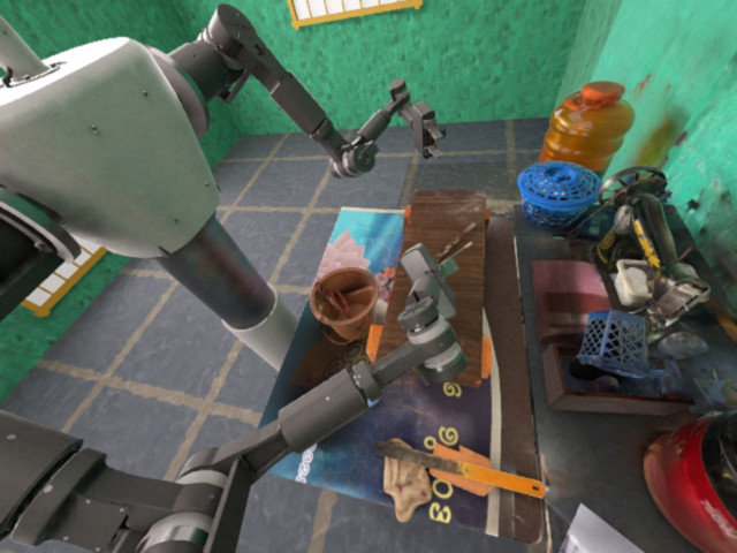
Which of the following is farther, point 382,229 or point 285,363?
point 382,229

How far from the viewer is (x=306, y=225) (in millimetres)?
2385

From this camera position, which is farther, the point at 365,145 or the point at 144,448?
the point at 144,448

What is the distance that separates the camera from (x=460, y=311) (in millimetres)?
658

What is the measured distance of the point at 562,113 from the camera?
3.548 ft

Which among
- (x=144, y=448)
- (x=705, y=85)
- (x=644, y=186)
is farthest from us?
(x=144, y=448)

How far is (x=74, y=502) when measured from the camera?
0.262 meters

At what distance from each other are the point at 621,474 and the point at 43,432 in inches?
33.80

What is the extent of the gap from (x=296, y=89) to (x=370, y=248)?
49.5cm

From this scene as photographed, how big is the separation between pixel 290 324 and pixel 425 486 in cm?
59.4

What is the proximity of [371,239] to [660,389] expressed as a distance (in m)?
0.814

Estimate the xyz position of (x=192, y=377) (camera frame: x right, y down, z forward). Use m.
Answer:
(-1.034, 0.593, 1.727)

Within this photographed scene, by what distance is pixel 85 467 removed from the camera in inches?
10.73

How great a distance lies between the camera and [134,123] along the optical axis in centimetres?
44.1

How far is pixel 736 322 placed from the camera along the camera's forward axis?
2.210 feet

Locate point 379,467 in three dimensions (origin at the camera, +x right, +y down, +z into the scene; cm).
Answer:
(2.3, 40.2, 62.0)

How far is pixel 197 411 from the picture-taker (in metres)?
1.594
